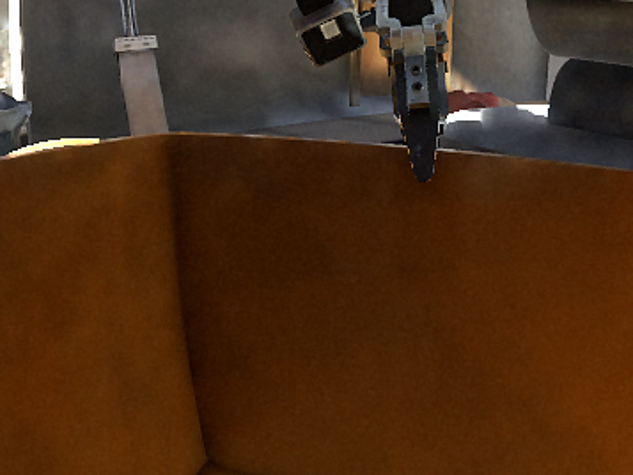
point (172, 109) depth (from camera) (centimeters):
166
point (70, 78) / point (190, 48) distance (centimeters):
50
camera depth of point (332, 321) (centimeters):
27
point (578, 392) depth (centimeters):
23
deeper object, point (70, 78) vs point (190, 48):
point (190, 48)
distance point (172, 109) to point (332, 321) (centimeters):
161
point (406, 335) behind point (4, 286) (depth) (centimeters):
9
